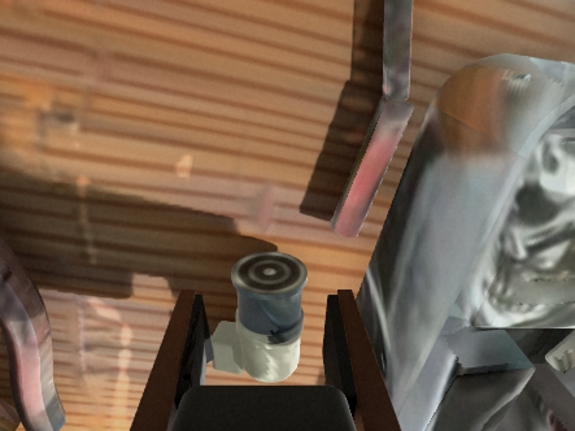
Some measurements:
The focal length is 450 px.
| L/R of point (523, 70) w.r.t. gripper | right |
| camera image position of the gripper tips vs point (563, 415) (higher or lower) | higher |
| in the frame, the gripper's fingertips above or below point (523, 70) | below |
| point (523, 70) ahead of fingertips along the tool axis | 0.009 metres |
